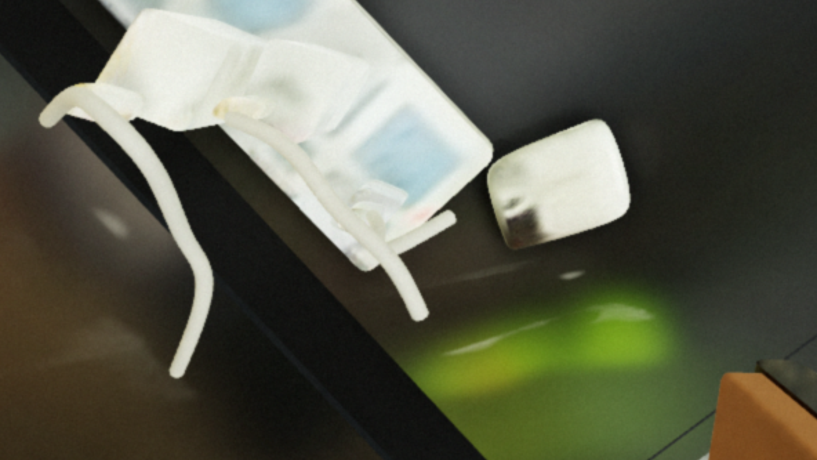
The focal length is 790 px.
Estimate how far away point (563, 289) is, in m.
0.35
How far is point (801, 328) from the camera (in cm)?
34.0
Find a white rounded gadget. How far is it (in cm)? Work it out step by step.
Location: (558, 177)
Edge pixels: (493, 207), (623, 163)
Apparent span = sqrt((623 - 493)^2 + (207 - 163)^2) = 137 px
Actual span: about 5.4 cm
Distance from the camera = focal length * actual span / apparent span = 790 * 5.4 / 137 = 31.1 cm
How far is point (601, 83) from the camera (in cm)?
33.0
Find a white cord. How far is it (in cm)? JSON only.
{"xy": [175, 209], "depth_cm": 20.7}
